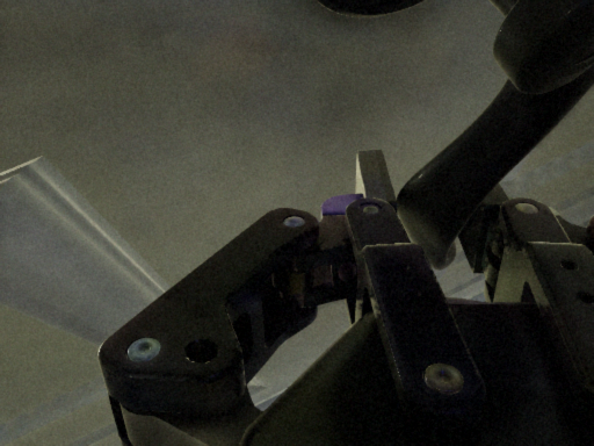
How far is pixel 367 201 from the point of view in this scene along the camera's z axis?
0.419ft

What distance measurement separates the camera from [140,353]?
85 millimetres

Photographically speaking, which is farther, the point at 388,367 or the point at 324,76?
the point at 324,76

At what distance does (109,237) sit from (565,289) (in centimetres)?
14.6

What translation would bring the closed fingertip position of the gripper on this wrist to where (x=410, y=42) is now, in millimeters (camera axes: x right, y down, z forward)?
(-3, -41, -9)

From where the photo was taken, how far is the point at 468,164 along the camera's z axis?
0.124m

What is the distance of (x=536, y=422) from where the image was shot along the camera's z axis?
0.245ft

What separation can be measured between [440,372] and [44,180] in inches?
4.75

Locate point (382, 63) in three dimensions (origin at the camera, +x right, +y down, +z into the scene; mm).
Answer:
(26, -49, 163)

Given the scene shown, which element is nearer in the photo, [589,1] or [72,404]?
[589,1]

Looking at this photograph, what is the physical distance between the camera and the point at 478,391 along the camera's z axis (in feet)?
0.235

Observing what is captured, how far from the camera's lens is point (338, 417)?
0.251 feet

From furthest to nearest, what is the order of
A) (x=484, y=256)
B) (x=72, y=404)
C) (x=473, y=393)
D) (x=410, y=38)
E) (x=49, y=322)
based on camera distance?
(x=72, y=404) > (x=49, y=322) > (x=410, y=38) > (x=484, y=256) > (x=473, y=393)

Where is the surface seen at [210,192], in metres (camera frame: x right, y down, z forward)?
(-0.030, -0.011, 0.184)

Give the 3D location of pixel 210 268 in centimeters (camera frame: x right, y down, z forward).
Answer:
(-1.7, 0.9, 10.5)

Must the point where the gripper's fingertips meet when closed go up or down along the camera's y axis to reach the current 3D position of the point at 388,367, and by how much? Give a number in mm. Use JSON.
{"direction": "down", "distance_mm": 37}

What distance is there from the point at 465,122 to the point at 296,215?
0.455ft

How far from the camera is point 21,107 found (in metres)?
0.115

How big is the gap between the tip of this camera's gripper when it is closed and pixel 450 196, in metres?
0.039

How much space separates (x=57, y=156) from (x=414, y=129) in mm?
137

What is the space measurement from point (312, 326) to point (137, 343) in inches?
15.53

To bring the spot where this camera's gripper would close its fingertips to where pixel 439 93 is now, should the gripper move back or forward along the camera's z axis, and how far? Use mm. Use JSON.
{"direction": "forward", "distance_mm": 28}

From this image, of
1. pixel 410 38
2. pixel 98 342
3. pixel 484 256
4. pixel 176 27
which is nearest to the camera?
pixel 176 27

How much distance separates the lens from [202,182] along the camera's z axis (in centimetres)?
17.6

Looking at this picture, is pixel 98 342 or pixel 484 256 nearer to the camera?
pixel 484 256

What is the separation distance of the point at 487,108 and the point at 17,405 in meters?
0.290

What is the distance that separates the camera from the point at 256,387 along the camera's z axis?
0.676m
